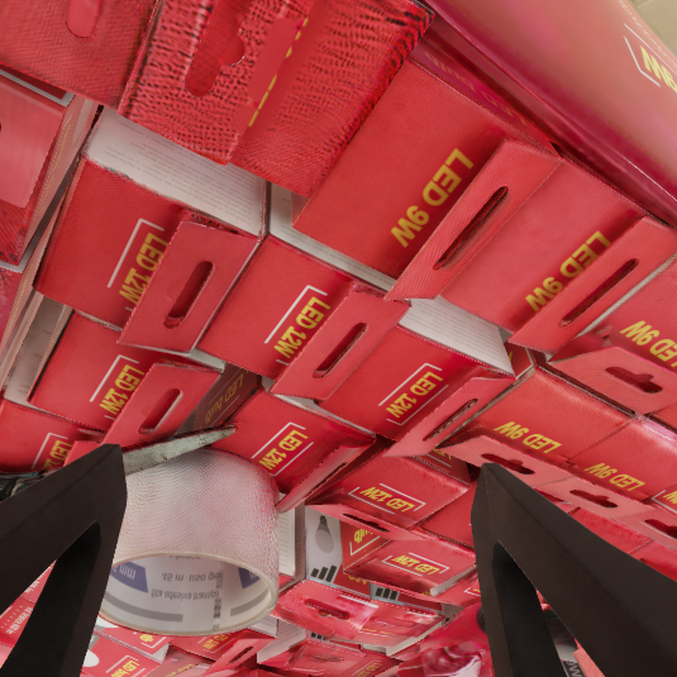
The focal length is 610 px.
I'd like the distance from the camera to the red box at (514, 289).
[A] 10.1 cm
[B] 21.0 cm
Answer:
B
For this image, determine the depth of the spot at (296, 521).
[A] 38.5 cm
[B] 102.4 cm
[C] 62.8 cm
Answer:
A
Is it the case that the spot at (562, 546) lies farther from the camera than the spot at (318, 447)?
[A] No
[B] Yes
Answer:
A
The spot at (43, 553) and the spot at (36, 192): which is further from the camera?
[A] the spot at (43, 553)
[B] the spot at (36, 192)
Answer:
B
